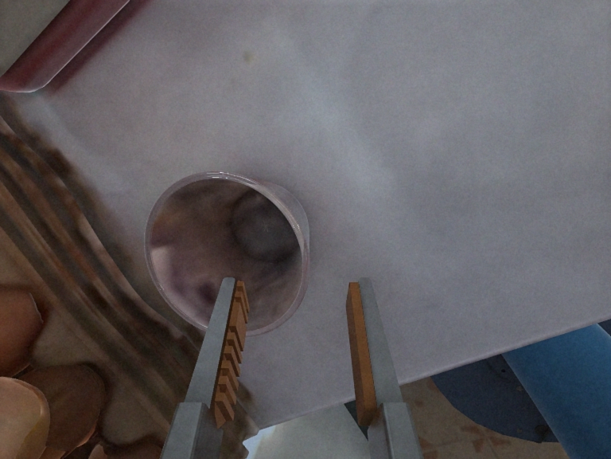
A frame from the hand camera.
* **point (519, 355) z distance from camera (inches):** 23.6
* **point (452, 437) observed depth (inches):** 43.2
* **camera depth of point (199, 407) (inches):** 2.8
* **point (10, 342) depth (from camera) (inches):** 5.4
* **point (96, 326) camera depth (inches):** 6.7
